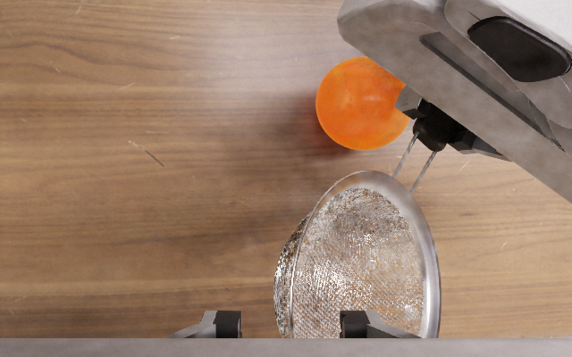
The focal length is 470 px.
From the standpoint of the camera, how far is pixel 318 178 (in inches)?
17.31

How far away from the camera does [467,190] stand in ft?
1.49

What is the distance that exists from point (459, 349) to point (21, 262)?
0.40 meters

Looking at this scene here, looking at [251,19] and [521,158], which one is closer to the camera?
[521,158]

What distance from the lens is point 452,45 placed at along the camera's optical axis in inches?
7.83

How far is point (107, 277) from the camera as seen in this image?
1.397 ft

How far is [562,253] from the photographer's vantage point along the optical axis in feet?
1.54

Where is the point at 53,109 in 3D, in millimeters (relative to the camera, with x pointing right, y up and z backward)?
(-203, 60, -412)

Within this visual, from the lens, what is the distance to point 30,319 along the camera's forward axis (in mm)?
421

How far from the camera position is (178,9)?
41.7 centimetres

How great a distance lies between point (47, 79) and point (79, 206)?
113 millimetres

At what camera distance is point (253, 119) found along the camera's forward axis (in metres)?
0.43

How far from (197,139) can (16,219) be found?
0.17 m

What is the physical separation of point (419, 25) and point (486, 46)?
0.113ft

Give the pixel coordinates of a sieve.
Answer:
(432, 131)

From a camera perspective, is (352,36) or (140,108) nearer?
(352,36)

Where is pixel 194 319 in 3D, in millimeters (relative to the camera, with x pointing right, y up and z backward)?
(-85, -131, -436)

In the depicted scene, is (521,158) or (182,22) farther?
(182,22)
